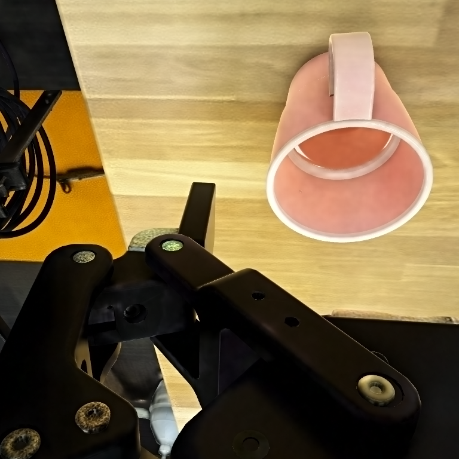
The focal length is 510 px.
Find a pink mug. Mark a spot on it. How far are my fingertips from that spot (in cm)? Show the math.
Where the fingertips would meet: pixel (348, 200), depth: about 17.0 cm
Pink mug: pixel (355, 176), depth: about 23.5 cm
Forward = object depth - fingertip depth = 23.5 - 17.0 = 6.5 cm
Right of the fingertips: about 1.9 cm
Down from the fingertips: about -1.5 cm
Total distance = sqrt(forward^2 + right^2 + down^2) = sqrt(6.5^2 + 1.9^2 + (-1.5)^2) = 6.9 cm
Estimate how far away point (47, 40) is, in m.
1.018
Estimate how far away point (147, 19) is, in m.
0.222
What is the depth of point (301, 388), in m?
0.078
